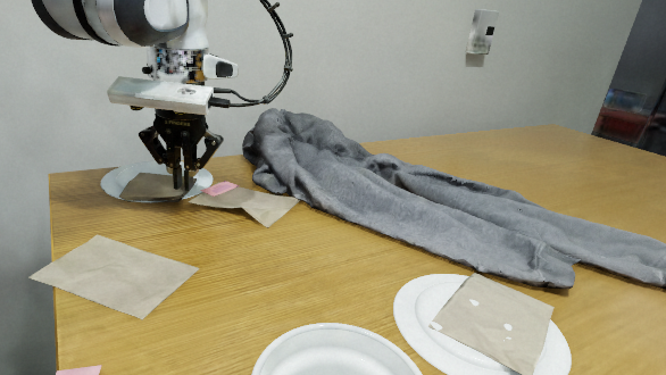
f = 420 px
Estimate the true distance between the white plate at (554, 371) and the brown napkin at (149, 192). In millimetres, please. -> 601 millimetres
How far is point (409, 35) from where the picture was taken? In millimetres, please. -> 1228 millimetres
From point (358, 33), how far is the grey garment at (284, 147)? In millimetres, please. -> 506 millimetres
Figure out whether the white plate at (554, 371) or the brown napkin at (149, 192) is nearer the camera. -> the white plate
